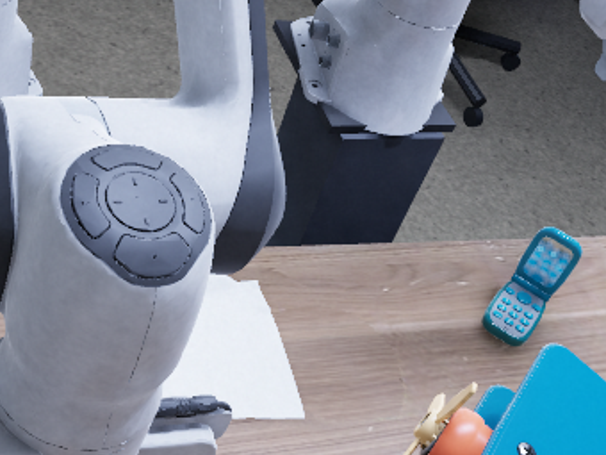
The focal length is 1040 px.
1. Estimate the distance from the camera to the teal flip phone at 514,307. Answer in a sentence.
It's roughly 106.1 cm from the lens.
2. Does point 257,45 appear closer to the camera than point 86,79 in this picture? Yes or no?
Yes
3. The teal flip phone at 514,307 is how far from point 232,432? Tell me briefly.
approx 34.6 cm
